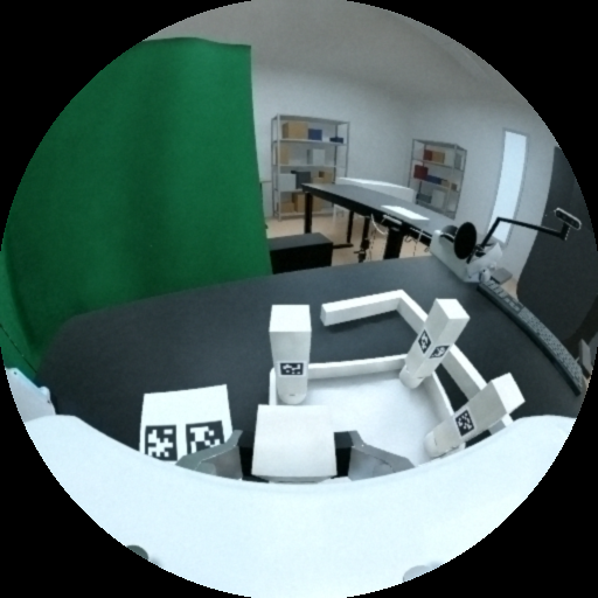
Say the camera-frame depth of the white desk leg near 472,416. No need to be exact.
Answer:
~11 centimetres
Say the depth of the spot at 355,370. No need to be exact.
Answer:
~25 centimetres
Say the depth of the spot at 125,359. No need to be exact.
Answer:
~26 centimetres
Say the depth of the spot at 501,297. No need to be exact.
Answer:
~37 centimetres
